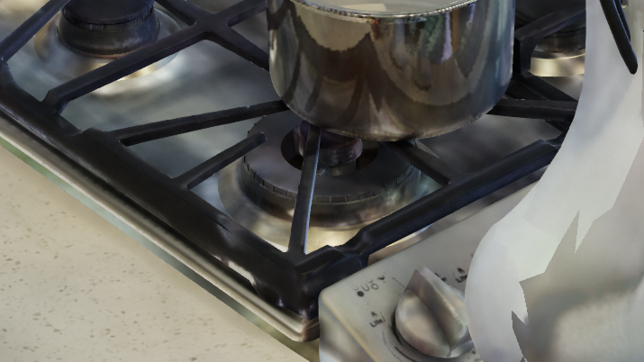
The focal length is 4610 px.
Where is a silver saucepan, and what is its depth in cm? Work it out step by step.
Pixel: (451, 76)
Edge pixels: (269, 62), (513, 54)
Span in the image = sqrt((513 - 269)^2 + (62 - 54)^2) = 244 px
Physical span: about 15.5 cm
Depth = focal length * physical span / span in the image = 4610 * 15.5 / 244 = 292.8 cm
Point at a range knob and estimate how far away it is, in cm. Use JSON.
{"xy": [439, 312], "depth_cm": 278.1}
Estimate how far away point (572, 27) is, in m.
3.13
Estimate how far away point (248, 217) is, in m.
2.98
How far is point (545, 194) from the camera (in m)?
2.43
